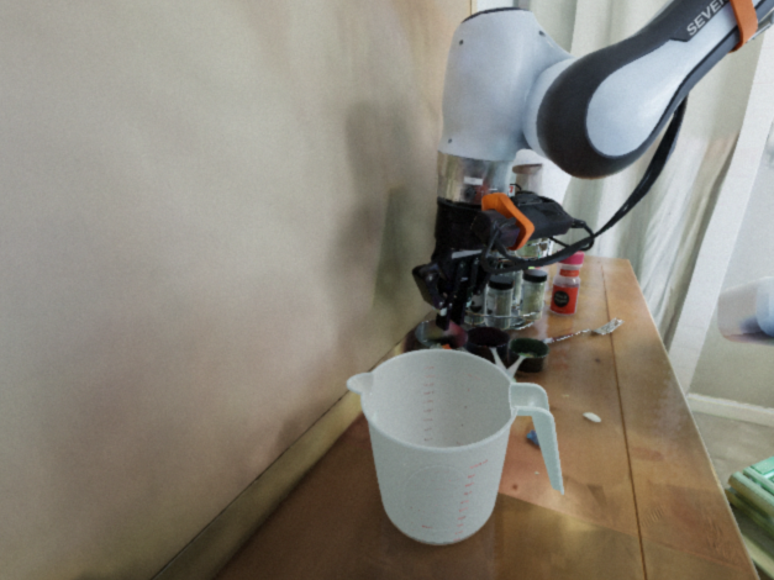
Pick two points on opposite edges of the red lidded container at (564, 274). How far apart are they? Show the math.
Real span ≈ 10.5 cm
Opposite edges: (562, 314), (569, 264)
Span in the image = √((569 − 562)² + (314 − 264)²) = 50 px
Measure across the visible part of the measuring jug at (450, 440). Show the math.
Real span ≈ 14.0 cm
Opposite edges: (375, 464), (549, 411)
Span in the image = √((549 − 375)² + (464 − 411)²) = 182 px
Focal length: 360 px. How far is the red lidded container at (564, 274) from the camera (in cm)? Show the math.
Distance = focal length × real span ÷ span in the image = 360 × 10.5 ÷ 50 = 75.6 cm
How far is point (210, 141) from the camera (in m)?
0.25
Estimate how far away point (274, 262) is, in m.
0.31
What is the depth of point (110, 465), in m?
0.21
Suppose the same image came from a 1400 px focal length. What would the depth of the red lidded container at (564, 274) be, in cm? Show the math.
Distance = focal length × real span ÷ span in the image = 1400 × 10.5 ÷ 50 = 294.0 cm
